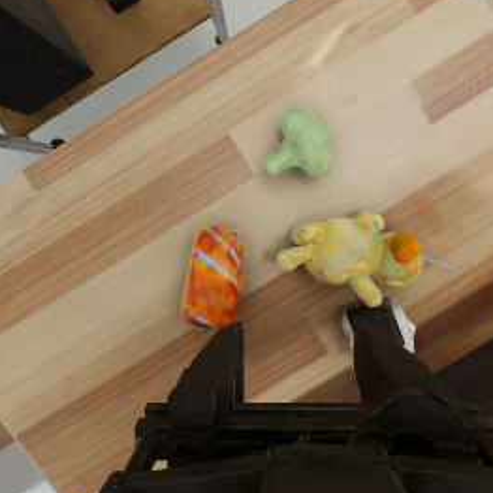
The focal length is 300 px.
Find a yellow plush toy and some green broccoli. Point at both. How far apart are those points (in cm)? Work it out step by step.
Yellow plush toy: at (388, 260), depth ≈ 16.0 cm
Green broccoli: at (311, 136), depth ≈ 15.0 cm
Offset in the image plane ≈ 7.7 cm
Depth offset = 16.0 − 15.0 = 1.0 cm
Straight-line distance = √(offset in the image plane² + depth offset²) = √(7.7² + 1.0²) = 7.8 cm
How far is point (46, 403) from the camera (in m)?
0.19
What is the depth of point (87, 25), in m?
0.59
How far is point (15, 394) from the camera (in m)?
0.19
